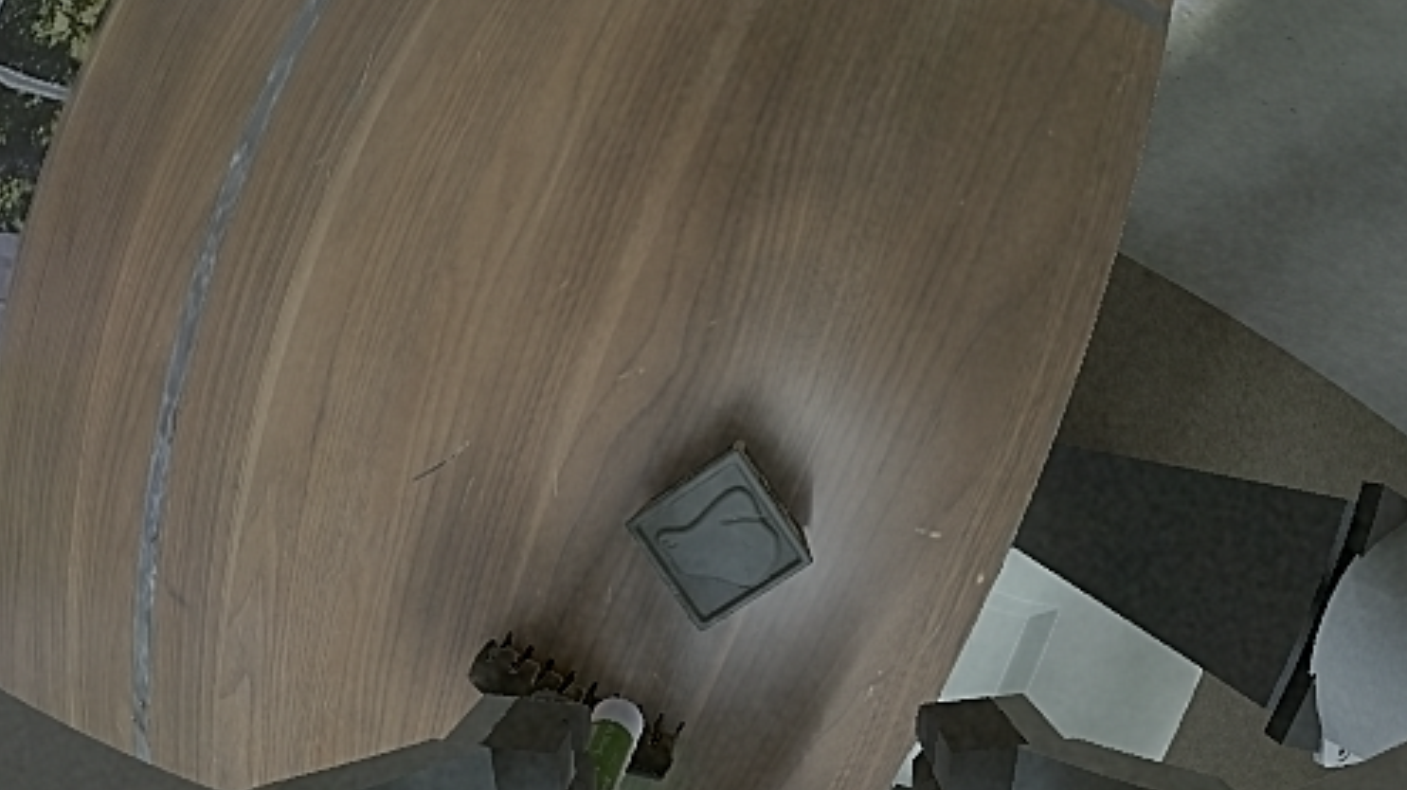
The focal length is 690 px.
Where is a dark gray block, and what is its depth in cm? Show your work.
Location: (731, 564)
Opposite edges: (681, 477), (760, 596)
Apparent size = √((760 − 681)² + (596 − 477)²) = 143 px
Real size ≈ 5.7 cm
Distance from the camera = focal length × real size / apparent size = 690 × 5.7 / 143 = 27.5 cm
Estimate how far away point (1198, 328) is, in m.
1.15
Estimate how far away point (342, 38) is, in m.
0.31
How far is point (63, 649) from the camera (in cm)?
32.5
